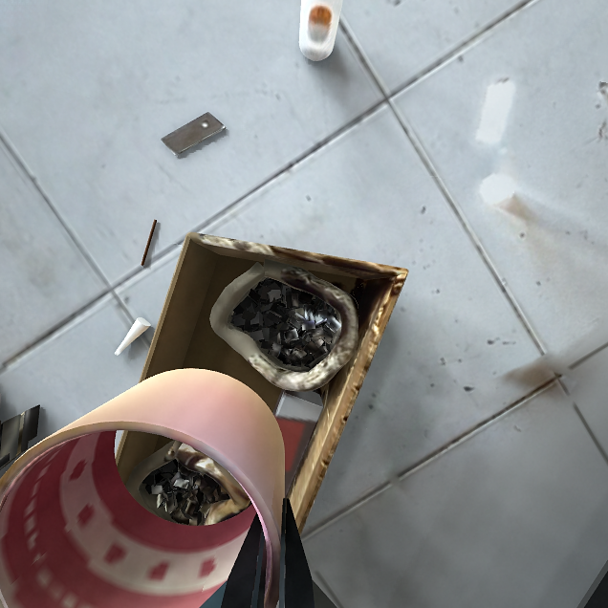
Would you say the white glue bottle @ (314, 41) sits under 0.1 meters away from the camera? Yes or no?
No.

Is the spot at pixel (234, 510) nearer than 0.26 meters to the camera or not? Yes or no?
Yes.

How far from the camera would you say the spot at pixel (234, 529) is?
The camera is 0.105 meters from the spot at pixel (234, 529).

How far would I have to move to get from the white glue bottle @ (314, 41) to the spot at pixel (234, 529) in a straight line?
Looks like 0.324 meters.

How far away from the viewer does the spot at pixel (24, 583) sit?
That's 0.065 meters.

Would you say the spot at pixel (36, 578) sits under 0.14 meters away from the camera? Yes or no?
Yes.

